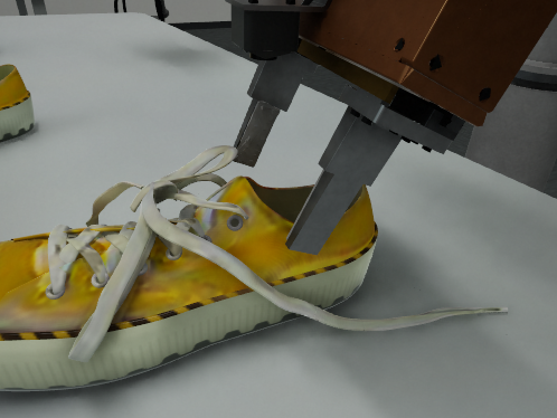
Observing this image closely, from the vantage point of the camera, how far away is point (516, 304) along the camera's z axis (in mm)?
255

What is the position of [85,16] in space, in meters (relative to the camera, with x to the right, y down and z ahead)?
(-0.486, -0.487, 1.114)

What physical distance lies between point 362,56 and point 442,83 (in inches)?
1.17

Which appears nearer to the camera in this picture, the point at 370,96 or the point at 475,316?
the point at 370,96

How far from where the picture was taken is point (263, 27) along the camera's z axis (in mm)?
174

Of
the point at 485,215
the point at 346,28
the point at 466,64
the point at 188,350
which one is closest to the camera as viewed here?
the point at 466,64

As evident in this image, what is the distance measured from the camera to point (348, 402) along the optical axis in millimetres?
196

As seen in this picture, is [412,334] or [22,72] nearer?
[412,334]

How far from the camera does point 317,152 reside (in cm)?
43.9

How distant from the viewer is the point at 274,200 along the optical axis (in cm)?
26.1

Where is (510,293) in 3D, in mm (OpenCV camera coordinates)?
(146, 53, 263)

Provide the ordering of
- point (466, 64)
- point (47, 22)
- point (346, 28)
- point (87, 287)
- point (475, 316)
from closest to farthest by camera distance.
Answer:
point (466, 64) < point (346, 28) < point (87, 287) < point (475, 316) < point (47, 22)

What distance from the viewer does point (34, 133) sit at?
1.493 ft

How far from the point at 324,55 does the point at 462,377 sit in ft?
0.549

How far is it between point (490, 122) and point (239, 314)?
75.3cm

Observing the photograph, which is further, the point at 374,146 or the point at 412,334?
the point at 412,334

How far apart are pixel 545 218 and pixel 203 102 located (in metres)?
0.411

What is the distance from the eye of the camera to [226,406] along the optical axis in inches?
7.63

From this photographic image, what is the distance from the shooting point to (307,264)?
0.220 meters

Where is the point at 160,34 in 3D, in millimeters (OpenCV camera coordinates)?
(-256, -380, 952)

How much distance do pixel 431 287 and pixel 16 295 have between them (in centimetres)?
22.2

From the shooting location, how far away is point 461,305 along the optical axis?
0.830ft

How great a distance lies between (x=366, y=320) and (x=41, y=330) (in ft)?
0.517
